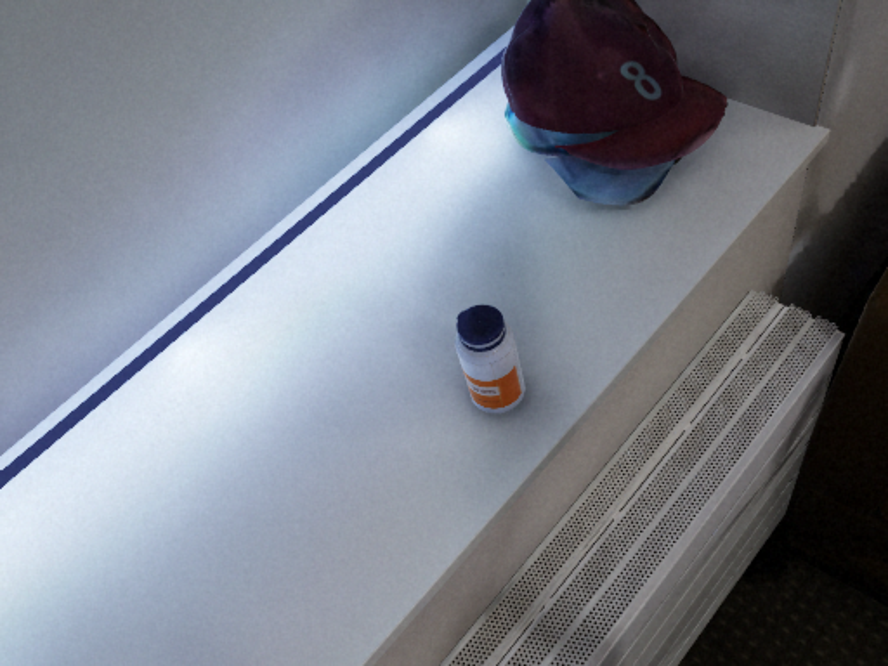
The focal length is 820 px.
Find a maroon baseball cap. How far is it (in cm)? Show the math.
Location: (587, 87)
Edge pixels: (525, 8), (676, 159)
Size in the image = sqrt((676 - 525)**2 + (159 - 8)**2) = 214 px
True size ~ 21.8 cm
Depth = focal length * true size / size in the image = 820 * 21.8 / 214 = 83.5 cm
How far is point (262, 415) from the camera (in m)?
0.797
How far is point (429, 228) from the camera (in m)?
0.908
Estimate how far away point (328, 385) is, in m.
0.803
